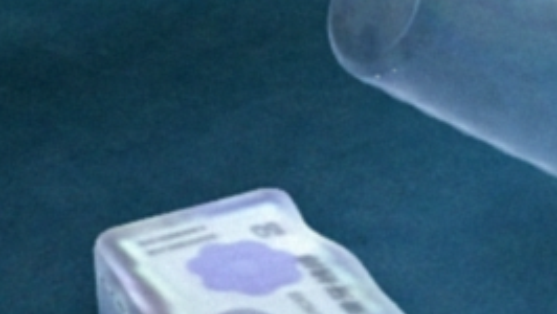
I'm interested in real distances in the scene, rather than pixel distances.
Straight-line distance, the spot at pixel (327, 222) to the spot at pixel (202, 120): 8.2 centimetres.
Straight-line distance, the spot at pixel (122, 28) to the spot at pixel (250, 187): 14.1 centimetres.
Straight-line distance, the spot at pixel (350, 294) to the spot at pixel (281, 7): 25.5 centimetres.
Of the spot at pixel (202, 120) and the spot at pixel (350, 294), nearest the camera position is the spot at pixel (350, 294).
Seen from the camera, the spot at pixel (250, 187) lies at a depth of 43.8 centimetres.
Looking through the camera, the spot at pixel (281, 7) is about 56.5 centimetres away.
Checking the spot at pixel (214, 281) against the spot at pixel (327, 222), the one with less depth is the spot at pixel (214, 281).
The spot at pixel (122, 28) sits 55.2 centimetres from the camera.
